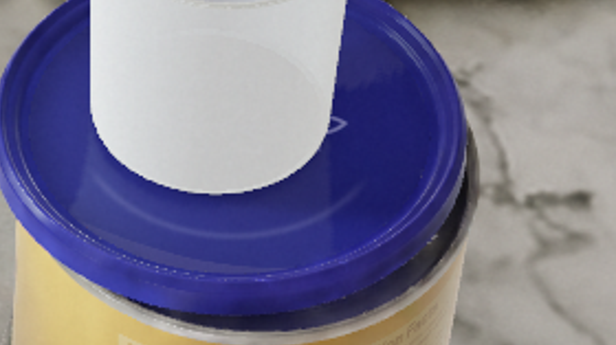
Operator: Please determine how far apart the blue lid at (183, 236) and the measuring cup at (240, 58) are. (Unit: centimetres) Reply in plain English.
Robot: It's about 3.8 cm.
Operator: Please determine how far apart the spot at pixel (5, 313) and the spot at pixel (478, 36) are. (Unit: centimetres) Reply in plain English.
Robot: It's about 14.1 cm.
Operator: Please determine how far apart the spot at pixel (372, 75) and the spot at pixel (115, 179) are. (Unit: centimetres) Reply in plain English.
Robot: It's about 5.5 cm.
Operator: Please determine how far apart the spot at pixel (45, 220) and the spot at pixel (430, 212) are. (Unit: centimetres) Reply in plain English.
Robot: It's about 6.8 cm.
